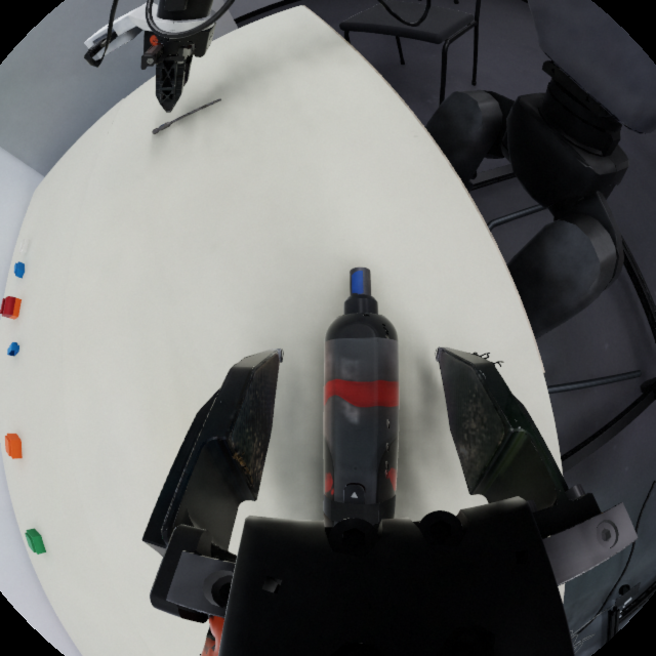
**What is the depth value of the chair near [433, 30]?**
23.4in

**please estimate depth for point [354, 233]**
6.4in

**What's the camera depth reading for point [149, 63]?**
5.3in

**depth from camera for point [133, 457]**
6.7in

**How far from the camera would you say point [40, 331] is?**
9.7in

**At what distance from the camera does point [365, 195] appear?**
6.6in

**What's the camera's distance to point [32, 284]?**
11.2in

